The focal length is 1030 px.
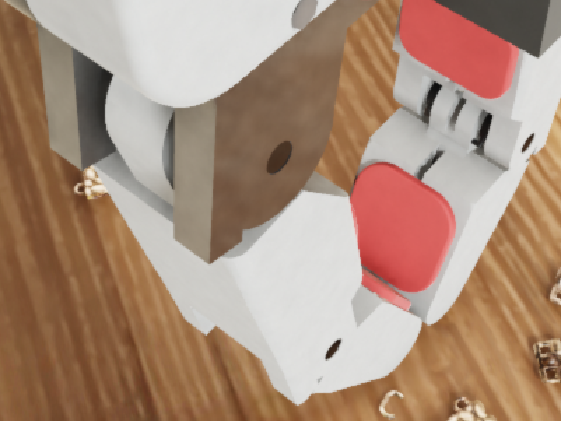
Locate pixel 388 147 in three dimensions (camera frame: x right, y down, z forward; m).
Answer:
(0.028, -0.016, 0.266)

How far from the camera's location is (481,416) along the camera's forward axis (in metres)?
0.268

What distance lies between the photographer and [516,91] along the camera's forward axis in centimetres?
23.2

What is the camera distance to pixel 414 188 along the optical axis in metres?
0.261

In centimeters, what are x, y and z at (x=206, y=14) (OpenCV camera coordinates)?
(-0.9, -2.3, 12.3)

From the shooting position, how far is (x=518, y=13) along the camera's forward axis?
0.147 metres

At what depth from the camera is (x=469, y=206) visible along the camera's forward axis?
0.255 meters

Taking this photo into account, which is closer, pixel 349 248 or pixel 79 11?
pixel 79 11

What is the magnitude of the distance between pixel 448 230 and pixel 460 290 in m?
0.034

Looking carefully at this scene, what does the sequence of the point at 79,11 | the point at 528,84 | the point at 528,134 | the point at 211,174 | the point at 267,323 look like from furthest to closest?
the point at 528,134
the point at 528,84
the point at 267,323
the point at 211,174
the point at 79,11

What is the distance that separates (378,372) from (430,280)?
2.8 cm

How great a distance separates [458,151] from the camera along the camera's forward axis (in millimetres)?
263

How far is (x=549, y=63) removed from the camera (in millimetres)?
235

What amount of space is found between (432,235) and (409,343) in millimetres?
33

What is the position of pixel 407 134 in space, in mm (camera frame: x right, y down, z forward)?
(33, -20, 268)

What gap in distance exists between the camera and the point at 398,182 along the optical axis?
0.263 meters

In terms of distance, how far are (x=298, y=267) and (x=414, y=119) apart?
9.6cm

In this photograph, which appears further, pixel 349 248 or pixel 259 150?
pixel 349 248

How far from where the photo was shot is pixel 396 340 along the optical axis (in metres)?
0.264

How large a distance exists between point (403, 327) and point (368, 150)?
0.156 feet

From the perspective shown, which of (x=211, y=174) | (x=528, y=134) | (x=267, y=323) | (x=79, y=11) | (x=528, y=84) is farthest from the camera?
(x=528, y=134)

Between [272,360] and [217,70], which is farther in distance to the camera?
[272,360]

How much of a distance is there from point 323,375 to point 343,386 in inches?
0.87
